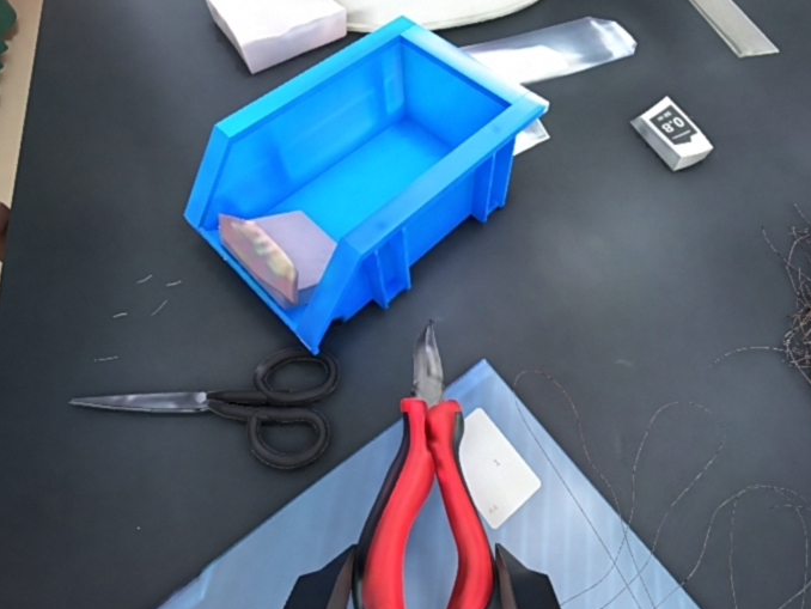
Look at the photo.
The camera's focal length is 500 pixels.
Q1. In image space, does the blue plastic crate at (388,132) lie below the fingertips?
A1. No.

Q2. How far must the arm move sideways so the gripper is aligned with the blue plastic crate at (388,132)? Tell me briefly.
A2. Something like 34 mm to the left.

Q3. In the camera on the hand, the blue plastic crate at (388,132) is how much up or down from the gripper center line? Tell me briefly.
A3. Shift 216 mm up to line up.

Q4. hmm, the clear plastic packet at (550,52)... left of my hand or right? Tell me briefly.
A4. Right, no doubt.

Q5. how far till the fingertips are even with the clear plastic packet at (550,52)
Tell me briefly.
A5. 232 mm.

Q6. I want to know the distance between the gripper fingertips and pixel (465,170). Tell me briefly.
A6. Something like 177 mm.

